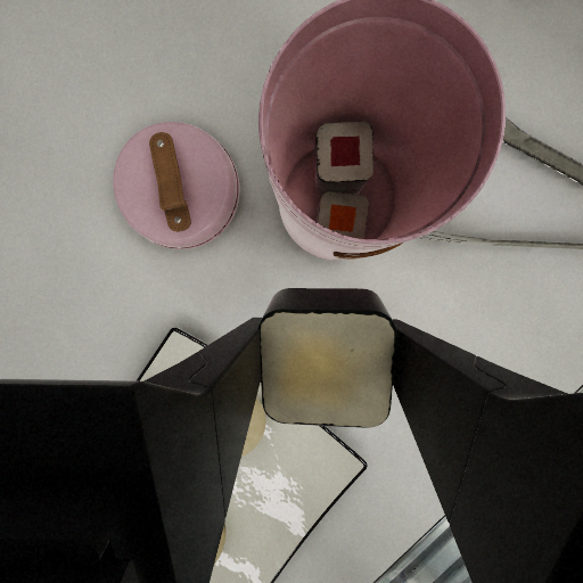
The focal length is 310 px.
camera to the pink lid located at column 157, row 165 distance pls
Measure in inches.
=> About 10.2 inches.
Give me the depth of the point at column 451, row 320. Measure in inches.
=> The depth is 11.4 inches.
how far is the pink lid located at column 157, row 165 from the sushi located at column 306, row 361 in real life
Measure in inches.
=> The distance is about 9.4 inches.
How far from the point at column 451, row 320 is the point at column 466, row 6, in inches?
=> 10.9 inches
Say which is more distant from the camera: the sushi located at column 306, row 361 or the point at column 333, row 50.
=> It would be the point at column 333, row 50.
Which is the far one, the point at column 519, row 57 or the point at column 432, row 471?
=> The farther one is the point at column 519, row 57.
